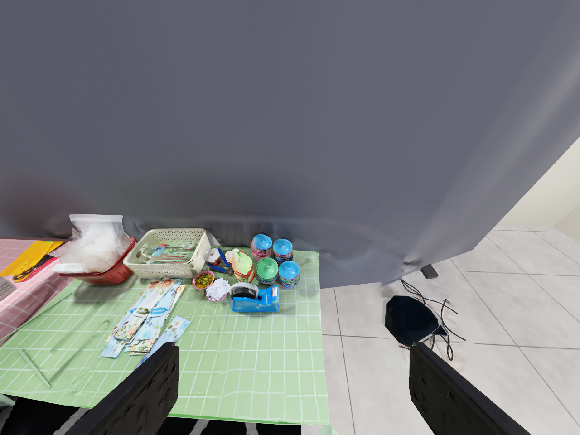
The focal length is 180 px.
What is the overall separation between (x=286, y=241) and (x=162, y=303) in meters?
0.487

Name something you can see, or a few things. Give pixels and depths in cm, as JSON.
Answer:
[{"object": "leaf-shaped bowl", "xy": [240, 265], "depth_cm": 68.6}, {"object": "cream cutlery basket", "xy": [145, 270], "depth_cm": 69.7}]

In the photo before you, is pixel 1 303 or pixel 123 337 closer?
pixel 123 337

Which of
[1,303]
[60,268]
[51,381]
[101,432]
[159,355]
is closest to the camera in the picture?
[101,432]

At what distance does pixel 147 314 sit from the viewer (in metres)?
0.607

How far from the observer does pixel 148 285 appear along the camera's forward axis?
70.5 cm

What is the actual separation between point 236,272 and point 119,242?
47.0 cm

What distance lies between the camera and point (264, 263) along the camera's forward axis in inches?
27.53

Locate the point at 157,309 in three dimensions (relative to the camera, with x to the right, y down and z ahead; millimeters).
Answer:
(-451, 312, 623)

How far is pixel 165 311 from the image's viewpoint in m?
0.619

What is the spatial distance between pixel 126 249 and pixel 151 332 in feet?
1.099

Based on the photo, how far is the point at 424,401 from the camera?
68 mm

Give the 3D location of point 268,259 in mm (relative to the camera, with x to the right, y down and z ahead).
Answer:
(-83, 159, 696)

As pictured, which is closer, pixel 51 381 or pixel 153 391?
pixel 153 391

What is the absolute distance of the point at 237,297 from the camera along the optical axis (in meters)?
0.600

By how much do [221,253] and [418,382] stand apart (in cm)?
77.4

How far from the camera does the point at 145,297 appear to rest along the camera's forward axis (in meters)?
0.664

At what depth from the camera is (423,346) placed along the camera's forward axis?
0.074m
